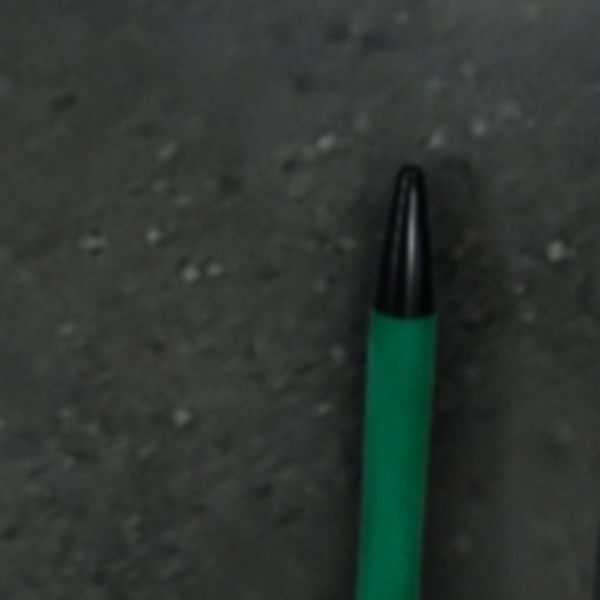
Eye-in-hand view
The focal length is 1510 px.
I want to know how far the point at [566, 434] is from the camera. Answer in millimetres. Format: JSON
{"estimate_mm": 250}
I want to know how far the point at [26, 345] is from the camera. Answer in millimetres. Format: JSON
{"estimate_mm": 238}
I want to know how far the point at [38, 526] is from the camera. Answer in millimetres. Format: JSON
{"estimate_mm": 255}
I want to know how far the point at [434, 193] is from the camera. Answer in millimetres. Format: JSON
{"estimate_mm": 229}
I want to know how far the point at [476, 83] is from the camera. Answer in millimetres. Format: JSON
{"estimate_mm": 221}
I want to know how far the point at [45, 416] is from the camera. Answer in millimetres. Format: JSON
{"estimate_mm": 244}
